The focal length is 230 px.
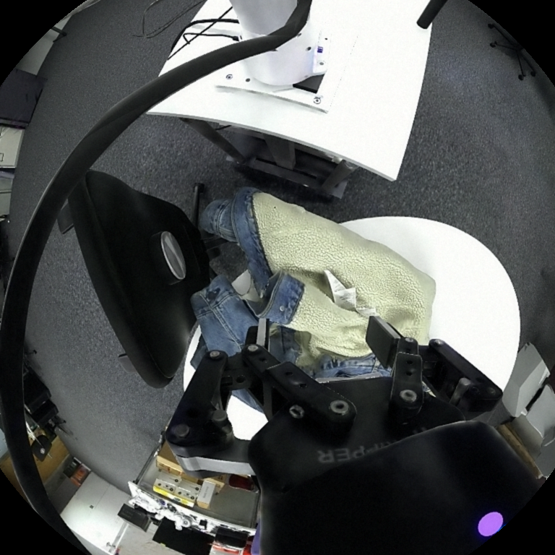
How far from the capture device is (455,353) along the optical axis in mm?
95

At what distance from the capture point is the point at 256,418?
0.618 m

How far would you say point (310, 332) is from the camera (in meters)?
0.458

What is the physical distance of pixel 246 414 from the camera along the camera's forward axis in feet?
2.026

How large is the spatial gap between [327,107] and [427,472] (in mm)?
497

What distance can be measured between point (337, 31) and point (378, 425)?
0.647 meters

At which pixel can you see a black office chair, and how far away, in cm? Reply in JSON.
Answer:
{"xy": [155, 265], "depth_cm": 40.5}

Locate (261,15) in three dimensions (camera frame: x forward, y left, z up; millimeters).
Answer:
(158, 21, 336)

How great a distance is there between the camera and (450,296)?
46.9cm

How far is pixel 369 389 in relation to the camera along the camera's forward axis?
0.268 feet

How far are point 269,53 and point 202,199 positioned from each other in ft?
3.341

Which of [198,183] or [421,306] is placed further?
[198,183]

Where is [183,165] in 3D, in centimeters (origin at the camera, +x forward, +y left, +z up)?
(113.9, 53.1, 63.4)

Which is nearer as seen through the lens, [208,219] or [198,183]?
[208,219]

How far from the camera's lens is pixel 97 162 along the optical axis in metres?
1.169

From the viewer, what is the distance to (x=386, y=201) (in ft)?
3.585

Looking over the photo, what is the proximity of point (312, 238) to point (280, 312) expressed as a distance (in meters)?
0.136

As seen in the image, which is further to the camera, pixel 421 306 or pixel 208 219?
pixel 208 219
